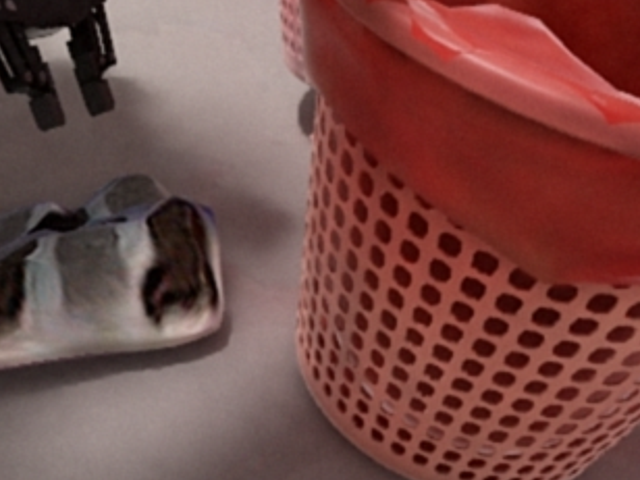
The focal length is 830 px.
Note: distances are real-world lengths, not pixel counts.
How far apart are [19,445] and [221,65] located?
44.9 cm

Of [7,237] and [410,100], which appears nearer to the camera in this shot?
[410,100]

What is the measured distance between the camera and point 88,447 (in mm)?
436

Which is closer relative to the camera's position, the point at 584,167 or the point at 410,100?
the point at 584,167

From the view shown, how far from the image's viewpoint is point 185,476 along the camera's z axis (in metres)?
0.436

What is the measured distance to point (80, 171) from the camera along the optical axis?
24.04 inches

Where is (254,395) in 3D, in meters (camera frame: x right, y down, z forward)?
(-0.040, 0.092, 0.486)

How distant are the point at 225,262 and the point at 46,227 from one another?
0.408 feet

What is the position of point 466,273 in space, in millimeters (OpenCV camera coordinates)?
(58, 14, 347)

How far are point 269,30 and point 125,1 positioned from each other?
149 millimetres

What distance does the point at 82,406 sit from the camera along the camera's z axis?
45.4 centimetres

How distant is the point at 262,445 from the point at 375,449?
0.062 m

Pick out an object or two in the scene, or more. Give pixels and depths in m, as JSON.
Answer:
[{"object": "towel", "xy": [138, 287], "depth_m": 0.478}, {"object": "lined pink basket", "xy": [618, 59], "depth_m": 0.517}]

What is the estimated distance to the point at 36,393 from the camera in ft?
1.489

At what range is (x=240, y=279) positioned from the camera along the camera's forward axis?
0.560 m

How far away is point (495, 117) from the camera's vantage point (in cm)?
28.3

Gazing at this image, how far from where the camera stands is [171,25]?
81.6 centimetres
